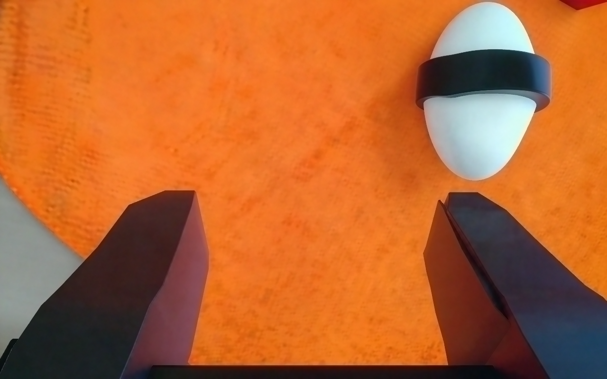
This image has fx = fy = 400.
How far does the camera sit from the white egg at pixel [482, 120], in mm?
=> I'd estimate 120 mm.
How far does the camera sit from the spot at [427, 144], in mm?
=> I'd estimate 155 mm.
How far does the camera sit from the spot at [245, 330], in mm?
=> I'd estimate 154 mm.
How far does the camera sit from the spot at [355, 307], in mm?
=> I'd estimate 162 mm.
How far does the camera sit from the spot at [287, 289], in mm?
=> I'd estimate 154 mm.
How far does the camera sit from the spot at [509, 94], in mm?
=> I'd estimate 118 mm.
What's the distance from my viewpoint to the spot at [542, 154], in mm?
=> 166 mm from the camera.
